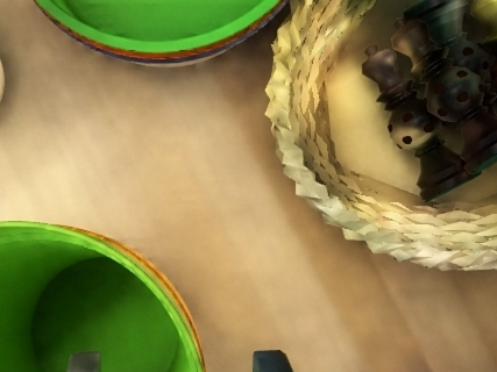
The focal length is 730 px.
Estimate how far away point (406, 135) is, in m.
0.31
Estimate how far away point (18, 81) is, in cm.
34.8
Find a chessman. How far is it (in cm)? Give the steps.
Position in the image: (414, 123)
Edges: (382, 50), (453, 189)
Span in the image = √((453 − 382)² + (189 − 50)²) = 156 px
Physical span ≈ 6.7 cm
Depth = focal length × physical span / span in the image = 730 × 6.7 / 156 = 31.4 cm
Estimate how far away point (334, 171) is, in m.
0.32
